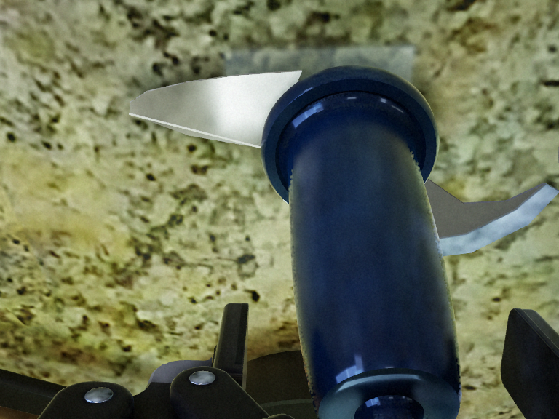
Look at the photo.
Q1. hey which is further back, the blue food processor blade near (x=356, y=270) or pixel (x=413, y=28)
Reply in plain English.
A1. Seen from the camera, of the blue food processor blade near (x=356, y=270) and pixel (x=413, y=28) the further one is pixel (x=413, y=28).

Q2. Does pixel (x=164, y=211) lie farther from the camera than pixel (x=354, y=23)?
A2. yes

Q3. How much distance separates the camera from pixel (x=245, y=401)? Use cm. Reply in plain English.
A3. Looking through the camera, pixel (x=245, y=401) is about 10.7 centimetres away.

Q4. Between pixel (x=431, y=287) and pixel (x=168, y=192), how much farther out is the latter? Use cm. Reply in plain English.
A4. With pixel (x=431, y=287) set to zero depth, pixel (x=168, y=192) sits at 10.9 centimetres.

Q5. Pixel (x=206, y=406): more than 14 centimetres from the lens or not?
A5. no

